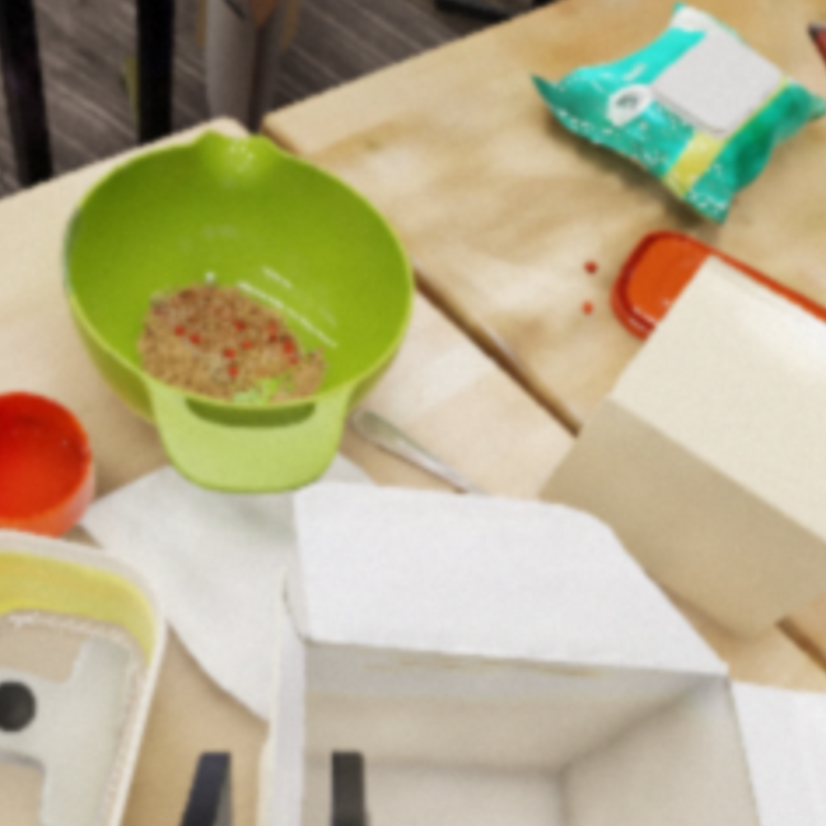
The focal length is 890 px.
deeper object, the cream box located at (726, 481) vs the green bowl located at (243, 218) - the green bowl
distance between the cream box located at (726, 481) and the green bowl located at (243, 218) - 31.9 cm
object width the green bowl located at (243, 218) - 18.6 cm
